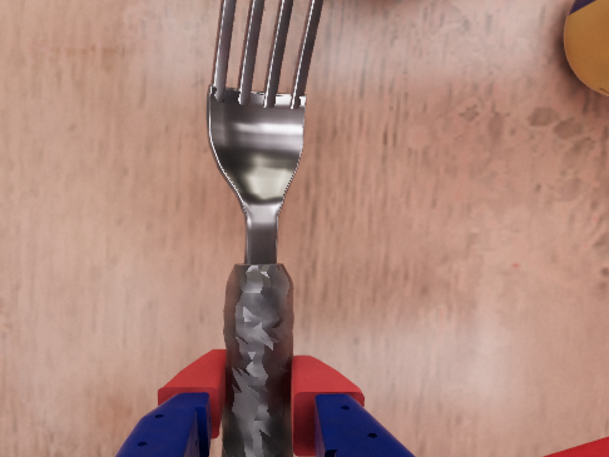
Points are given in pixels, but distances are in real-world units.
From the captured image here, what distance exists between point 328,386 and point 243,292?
29 mm

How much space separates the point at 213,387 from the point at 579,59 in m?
0.181

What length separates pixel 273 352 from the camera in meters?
0.118

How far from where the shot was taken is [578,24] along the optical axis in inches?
7.39

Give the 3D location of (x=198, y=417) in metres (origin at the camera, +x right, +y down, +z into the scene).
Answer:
(-0.023, 0.040, 0.101)

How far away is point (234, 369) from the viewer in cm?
11.6

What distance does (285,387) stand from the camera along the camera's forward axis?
0.393 ft

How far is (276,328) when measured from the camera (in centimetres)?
11.8

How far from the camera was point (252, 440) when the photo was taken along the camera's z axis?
0.116 m

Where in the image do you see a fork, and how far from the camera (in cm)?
(253, 152), 12.5 cm

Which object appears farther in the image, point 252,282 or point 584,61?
point 584,61

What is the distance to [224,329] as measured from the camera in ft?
0.389

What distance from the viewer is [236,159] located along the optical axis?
0.122 meters

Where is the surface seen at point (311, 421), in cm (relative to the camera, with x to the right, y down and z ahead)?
(0.1, 4.1, 10.3)

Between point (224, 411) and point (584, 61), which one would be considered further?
point (584, 61)

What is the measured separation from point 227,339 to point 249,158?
4.6 centimetres
